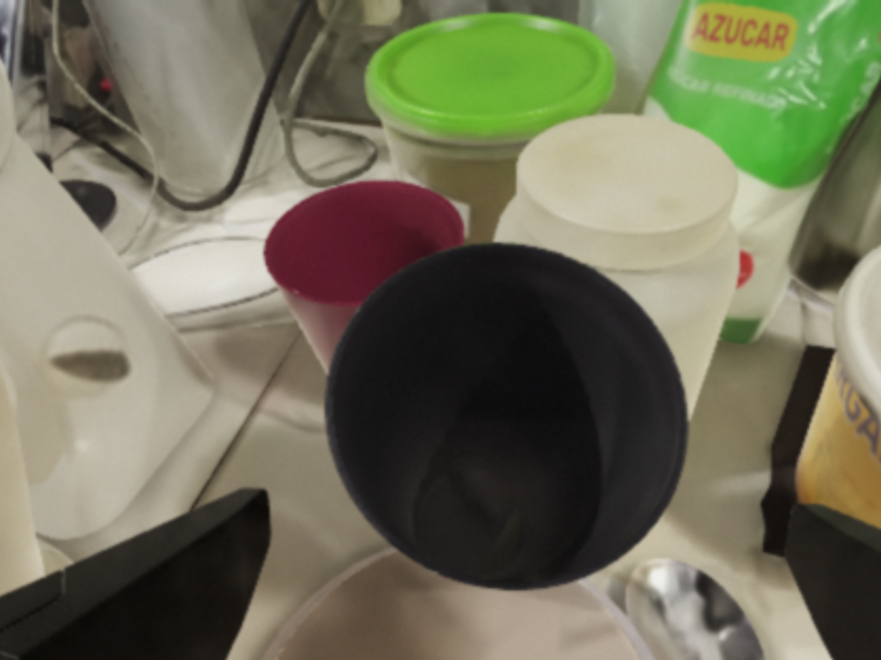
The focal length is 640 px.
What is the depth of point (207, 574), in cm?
8.6
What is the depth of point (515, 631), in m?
0.243
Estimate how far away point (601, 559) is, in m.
0.125
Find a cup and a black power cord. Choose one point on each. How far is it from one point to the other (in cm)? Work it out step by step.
Cup: pixel (504, 372), depth ≈ 20.6 cm
Black power cord: pixel (262, 98), depth ≈ 42.9 cm
Offset in the image plane ≈ 22.6 cm
Depth offset = 42.9 − 20.6 = 22.3 cm
Total distance = √(offset in the image plane² + depth offset²) = √(22.6² + 22.3²) = 31.7 cm
